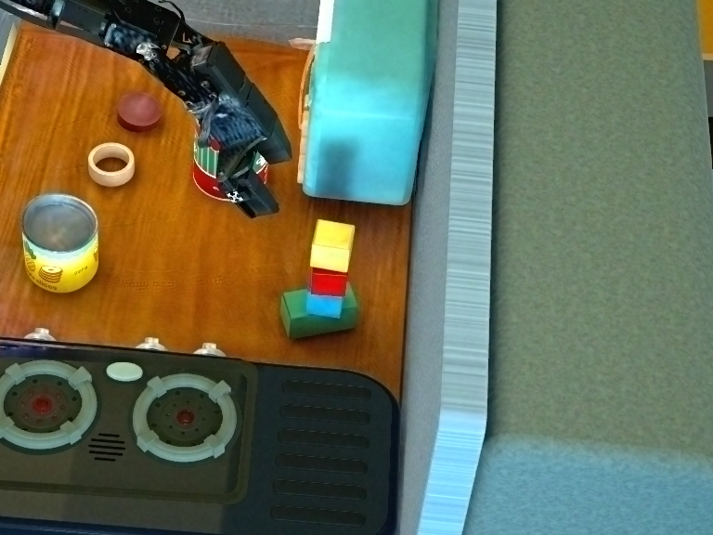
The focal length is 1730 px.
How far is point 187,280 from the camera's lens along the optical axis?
1.515 metres

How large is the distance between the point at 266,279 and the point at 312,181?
0.096 meters

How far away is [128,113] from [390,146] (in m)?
0.270

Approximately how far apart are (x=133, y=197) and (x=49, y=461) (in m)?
0.316

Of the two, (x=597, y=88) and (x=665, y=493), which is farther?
(x=597, y=88)

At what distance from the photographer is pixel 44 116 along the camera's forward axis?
1.625m

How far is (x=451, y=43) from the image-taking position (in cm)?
132.9

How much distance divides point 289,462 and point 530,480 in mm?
305

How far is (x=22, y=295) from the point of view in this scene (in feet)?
4.889

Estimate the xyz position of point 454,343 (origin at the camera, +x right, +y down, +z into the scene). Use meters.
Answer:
(0.062, 0.048, 1.103)

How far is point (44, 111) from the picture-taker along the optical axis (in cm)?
162.9

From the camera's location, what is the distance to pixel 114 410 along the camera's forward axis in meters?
1.375

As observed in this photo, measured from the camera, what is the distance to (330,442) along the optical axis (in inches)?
53.84

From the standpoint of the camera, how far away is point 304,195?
5.216 ft

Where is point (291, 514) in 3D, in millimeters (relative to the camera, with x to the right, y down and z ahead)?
(-49, 188, 1323)

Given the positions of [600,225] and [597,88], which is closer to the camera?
[600,225]

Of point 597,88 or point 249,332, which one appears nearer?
point 597,88
